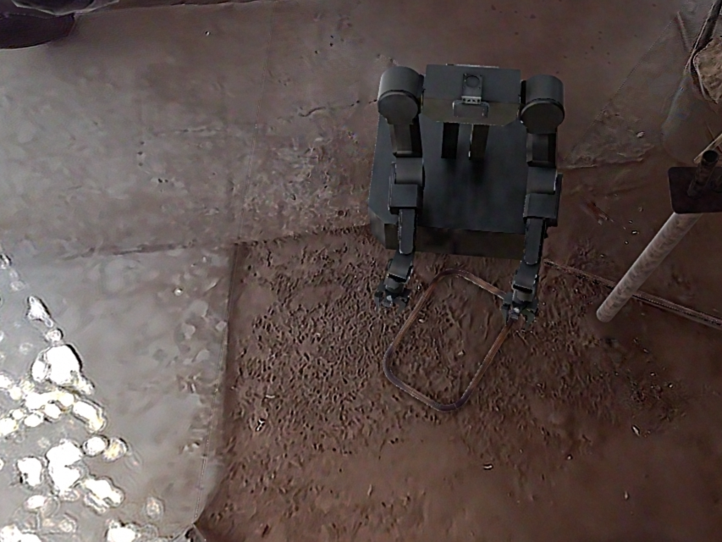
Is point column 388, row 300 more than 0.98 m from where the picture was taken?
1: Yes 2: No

1

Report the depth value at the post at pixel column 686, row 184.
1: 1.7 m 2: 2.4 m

1

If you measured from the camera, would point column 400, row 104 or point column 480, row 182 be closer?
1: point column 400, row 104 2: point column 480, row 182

1

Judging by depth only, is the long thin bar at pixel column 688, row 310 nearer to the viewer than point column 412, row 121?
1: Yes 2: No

2

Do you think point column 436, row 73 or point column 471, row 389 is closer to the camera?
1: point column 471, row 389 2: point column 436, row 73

2

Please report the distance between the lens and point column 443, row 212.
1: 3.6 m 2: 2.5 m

2

